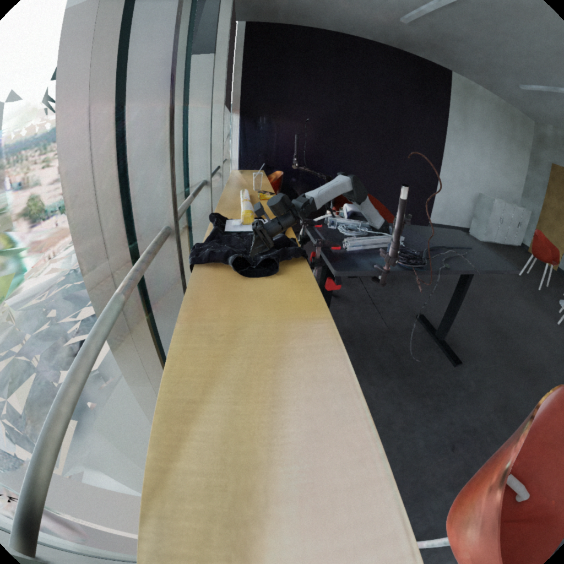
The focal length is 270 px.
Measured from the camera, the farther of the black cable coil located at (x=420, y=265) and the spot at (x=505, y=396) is the spot at (x=505, y=396).
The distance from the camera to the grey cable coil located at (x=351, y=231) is 1.19m.
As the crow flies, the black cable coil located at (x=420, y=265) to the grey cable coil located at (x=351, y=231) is 0.37m.
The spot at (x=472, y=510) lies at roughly 0.34m from the camera.
